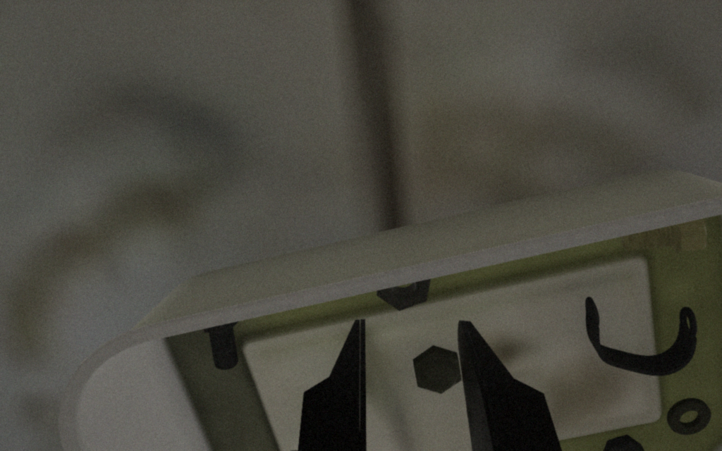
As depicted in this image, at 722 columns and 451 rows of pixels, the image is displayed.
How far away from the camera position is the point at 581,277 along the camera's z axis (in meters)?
0.198

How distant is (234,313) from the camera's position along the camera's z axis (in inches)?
5.90

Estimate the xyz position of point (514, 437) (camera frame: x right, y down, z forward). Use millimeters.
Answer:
(28, 39, 131)

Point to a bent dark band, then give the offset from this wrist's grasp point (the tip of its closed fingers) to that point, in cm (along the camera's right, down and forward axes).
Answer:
(650, 365), offset (7.0, 1.5, 2.7)

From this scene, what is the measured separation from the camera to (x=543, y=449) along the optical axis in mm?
128

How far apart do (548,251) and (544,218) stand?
2.4 cm

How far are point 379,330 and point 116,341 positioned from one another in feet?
0.255

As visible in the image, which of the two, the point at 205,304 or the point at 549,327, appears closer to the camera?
the point at 205,304

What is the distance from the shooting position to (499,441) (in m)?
0.130

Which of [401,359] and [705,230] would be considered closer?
[705,230]

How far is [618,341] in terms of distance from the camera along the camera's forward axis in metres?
0.206

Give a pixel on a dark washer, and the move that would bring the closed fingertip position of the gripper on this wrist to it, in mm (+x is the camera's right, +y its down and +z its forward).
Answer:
(694, 406), offset (89, 30, 40)

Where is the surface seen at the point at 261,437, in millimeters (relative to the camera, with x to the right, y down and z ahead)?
(-31, 67, 223)

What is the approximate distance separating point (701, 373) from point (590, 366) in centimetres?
3.5

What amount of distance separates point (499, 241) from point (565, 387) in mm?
78

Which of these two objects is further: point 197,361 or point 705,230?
point 197,361

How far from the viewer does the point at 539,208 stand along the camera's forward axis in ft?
0.581

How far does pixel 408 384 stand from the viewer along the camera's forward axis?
21.2 centimetres

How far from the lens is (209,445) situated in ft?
0.730

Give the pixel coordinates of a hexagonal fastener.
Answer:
(433, 376)
